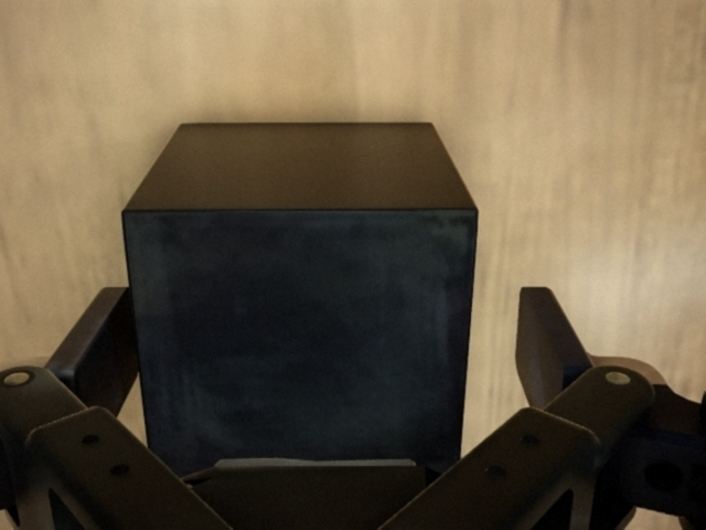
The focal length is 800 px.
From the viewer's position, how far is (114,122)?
207 millimetres

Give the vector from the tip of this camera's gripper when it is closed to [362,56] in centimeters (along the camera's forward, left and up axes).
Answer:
(1.1, -0.8, 6.2)

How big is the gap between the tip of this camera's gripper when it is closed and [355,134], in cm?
4.2

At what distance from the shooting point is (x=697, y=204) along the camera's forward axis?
222 millimetres

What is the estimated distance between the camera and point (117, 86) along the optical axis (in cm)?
20.4

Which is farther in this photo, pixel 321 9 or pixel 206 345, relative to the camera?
pixel 321 9

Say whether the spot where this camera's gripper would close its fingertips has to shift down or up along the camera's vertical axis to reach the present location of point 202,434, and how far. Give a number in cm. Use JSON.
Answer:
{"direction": "down", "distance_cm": 2.6}

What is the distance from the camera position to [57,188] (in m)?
0.214

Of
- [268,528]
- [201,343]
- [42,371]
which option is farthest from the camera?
[201,343]

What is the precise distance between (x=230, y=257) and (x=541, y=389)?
66mm

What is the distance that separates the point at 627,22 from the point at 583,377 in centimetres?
10.9

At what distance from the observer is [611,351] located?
9.42 inches

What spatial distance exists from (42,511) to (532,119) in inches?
5.94

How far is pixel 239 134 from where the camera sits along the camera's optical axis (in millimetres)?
197

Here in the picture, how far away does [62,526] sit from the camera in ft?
0.376

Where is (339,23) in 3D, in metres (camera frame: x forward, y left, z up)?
(0.199, 0.003, 0.060)

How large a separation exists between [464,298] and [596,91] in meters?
0.085

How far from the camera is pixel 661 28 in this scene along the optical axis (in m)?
0.202

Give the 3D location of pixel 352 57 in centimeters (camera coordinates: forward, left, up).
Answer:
(20.3, 0.0, 5.2)

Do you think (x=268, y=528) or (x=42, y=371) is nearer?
(x=268, y=528)

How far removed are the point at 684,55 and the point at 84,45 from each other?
0.152 meters

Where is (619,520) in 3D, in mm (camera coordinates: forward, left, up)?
(134, -44, -43)

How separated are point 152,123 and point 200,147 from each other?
29 mm

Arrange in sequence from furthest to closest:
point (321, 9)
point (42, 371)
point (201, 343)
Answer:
point (321, 9), point (201, 343), point (42, 371)

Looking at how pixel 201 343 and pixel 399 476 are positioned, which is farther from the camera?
pixel 201 343

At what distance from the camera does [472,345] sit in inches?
9.32

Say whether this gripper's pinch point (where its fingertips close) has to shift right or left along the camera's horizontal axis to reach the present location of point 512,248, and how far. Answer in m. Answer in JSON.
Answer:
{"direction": "right", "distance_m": 0.050}
